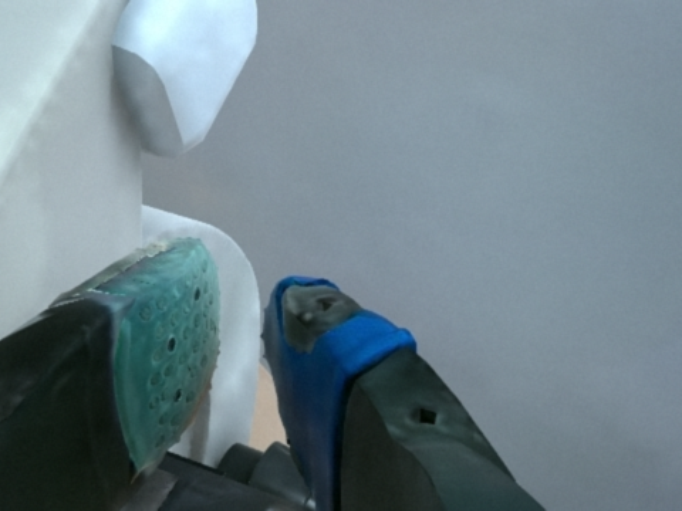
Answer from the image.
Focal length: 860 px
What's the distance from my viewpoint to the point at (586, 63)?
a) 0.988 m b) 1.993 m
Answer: a
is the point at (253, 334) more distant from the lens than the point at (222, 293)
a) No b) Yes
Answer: b
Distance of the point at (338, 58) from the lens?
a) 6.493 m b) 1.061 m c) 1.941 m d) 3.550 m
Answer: b
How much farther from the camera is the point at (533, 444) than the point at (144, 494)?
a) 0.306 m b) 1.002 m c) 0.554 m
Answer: b
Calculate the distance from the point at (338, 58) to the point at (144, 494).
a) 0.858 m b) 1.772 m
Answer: a
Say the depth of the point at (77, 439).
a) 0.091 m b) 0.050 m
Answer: a
